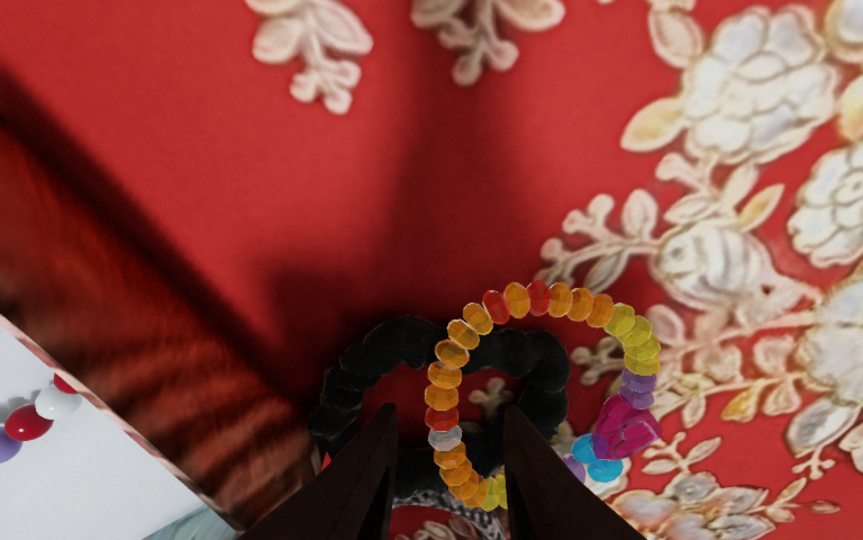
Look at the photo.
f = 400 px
To touch the orange bead bracelet at x=629, y=414, the robot must shift its gripper 48 mm right, 0 mm up and 5 mm forward.
In the photo, the point at x=18, y=348 is found to the left of the gripper.
In the wrist camera view, aligning the jaws with the point at x=636, y=62 takes a move of 37 mm right and 84 mm up.
Counting only the direction the gripper points, the point at x=636, y=62 is ahead of the jaw tips by 16 mm.
The approach depth from the fingertips to the point at x=626, y=23 is about 16 mm.
The camera sees the point at x=18, y=348 at a depth of 115 mm.
